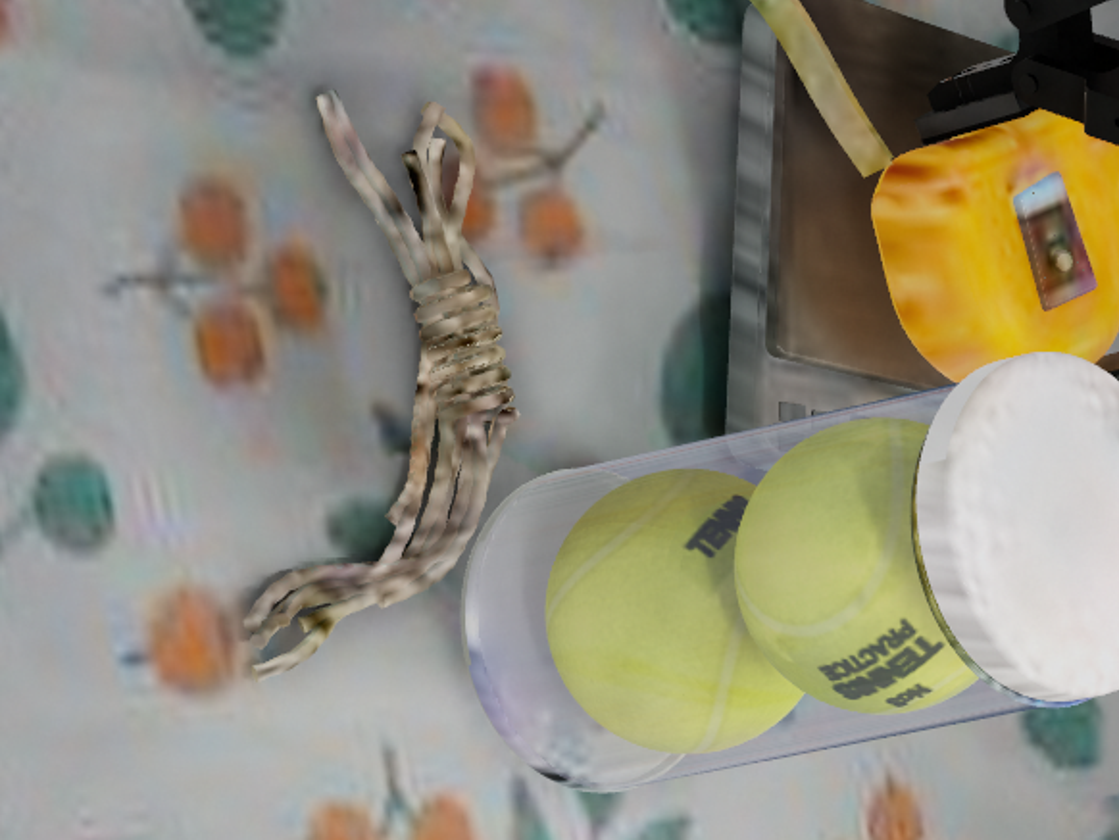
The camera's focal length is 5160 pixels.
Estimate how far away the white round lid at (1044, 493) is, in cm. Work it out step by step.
Real size ≈ 7.6 cm
Endpoints: (1010, 357), (1095, 695)
Apparent size = √((1095 − 1010)² + (695 − 357)²) = 349 px
Distance = focal length × real size ÷ apparent size = 5160 × 7.6 ÷ 349 = 112.4 cm
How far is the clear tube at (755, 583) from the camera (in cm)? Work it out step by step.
Real size ≈ 7.4 cm
Endpoints: (723, 436), (794, 754)
Apparent size = √((794 − 723)² + (754 − 436)²) = 326 px
Distance = focal length × real size ÷ apparent size = 5160 × 7.4 ÷ 326 = 117.1 cm
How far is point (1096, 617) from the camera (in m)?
1.12
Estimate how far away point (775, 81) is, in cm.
129.6
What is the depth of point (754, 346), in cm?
127.9
